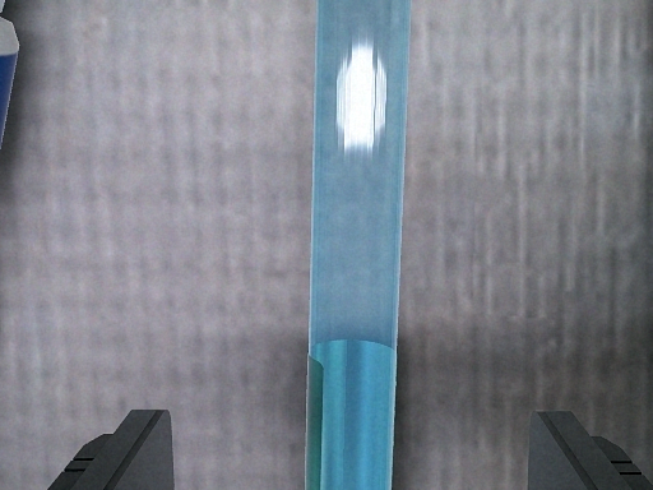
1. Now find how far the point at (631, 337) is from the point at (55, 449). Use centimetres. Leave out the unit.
18.6
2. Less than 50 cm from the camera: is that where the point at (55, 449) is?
Yes.
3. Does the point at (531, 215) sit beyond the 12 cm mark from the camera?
Yes.
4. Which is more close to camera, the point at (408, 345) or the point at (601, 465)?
point at (601, 465)
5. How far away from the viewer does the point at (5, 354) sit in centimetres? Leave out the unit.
23.3
